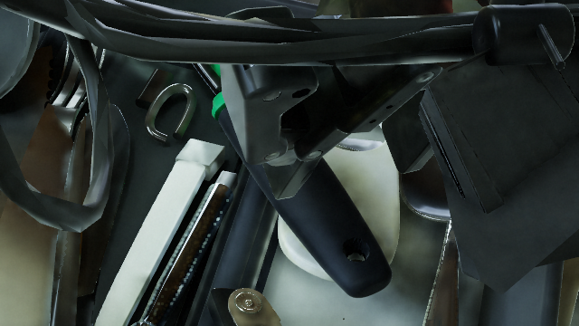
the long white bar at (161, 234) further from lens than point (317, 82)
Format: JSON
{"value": true}
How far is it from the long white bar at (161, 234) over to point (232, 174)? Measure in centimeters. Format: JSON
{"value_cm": 4.6}
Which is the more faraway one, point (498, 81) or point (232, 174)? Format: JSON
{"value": "point (232, 174)"}
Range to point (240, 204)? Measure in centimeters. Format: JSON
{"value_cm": 60.3}
